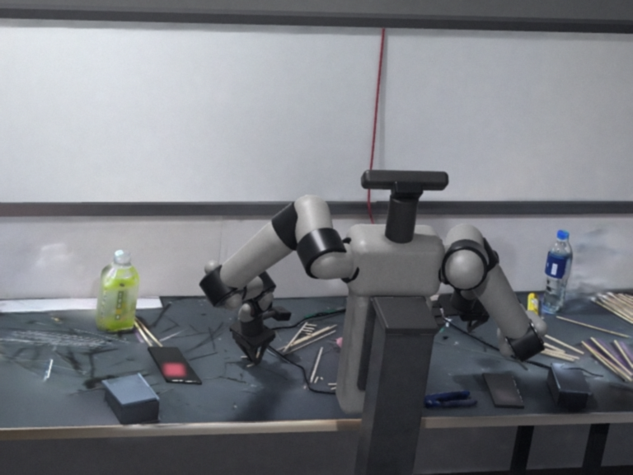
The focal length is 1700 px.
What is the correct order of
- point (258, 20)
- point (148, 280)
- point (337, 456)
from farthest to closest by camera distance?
1. point (337, 456)
2. point (148, 280)
3. point (258, 20)

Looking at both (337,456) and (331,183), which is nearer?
(331,183)

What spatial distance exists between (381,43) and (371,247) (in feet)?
2.924

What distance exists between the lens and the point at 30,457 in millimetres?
4539

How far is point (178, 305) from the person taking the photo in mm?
4363

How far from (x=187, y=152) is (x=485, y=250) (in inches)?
36.64

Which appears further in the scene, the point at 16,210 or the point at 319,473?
the point at 319,473

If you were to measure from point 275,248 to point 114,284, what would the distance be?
0.720 metres

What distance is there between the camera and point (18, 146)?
412.0 cm

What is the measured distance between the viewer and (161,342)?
13.730 feet

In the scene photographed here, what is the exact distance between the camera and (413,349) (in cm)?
342.7

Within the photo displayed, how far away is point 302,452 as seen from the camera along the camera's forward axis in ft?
15.533

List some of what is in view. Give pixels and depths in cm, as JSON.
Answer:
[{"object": "blue-grey box", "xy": [130, 392], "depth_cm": 386.1}, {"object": "white strip", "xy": [81, 304], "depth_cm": 430.8}, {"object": "phone", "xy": [167, 367], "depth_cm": 406.7}, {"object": "green plastic bottle", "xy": [125, 280], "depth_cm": 414.9}, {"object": "black box", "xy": [565, 382], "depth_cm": 413.1}, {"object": "blue pipe cutter", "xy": [458, 395], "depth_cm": 408.0}]

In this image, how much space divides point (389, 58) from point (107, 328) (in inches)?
38.25

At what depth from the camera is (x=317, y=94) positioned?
4.239m

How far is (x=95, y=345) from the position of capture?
13.583 feet

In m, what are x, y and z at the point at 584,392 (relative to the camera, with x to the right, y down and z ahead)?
(0.650, 0.376, 4.106)

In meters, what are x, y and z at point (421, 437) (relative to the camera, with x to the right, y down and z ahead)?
(0.298, 0.566, 4.805)
